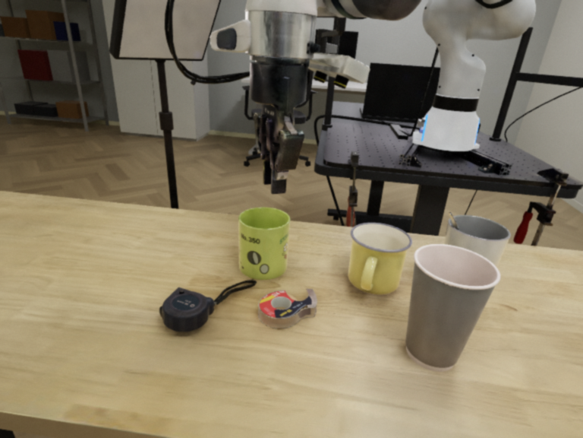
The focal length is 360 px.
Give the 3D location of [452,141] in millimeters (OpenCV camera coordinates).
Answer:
(441, -214, 989)

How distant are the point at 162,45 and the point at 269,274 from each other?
53.4 centimetres

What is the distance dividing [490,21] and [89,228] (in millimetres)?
1015

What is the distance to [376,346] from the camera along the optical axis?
1.559 ft

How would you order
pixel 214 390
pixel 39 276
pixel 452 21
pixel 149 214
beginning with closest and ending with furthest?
pixel 214 390 < pixel 39 276 < pixel 149 214 < pixel 452 21

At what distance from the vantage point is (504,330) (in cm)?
51.8

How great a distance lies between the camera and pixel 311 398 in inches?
15.71

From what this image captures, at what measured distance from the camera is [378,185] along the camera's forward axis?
7.351ft

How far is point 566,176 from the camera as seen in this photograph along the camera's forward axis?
87.6cm

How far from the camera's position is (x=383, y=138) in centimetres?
127.2

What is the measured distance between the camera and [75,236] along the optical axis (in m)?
0.688

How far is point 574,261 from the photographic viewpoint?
0.712 metres

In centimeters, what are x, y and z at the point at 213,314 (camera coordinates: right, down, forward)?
(-11.1, 13.6, 51.3)

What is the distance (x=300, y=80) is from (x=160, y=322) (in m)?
0.370

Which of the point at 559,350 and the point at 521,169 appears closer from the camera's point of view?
the point at 559,350

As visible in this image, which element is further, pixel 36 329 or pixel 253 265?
pixel 253 265

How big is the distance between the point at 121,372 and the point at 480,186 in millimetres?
897
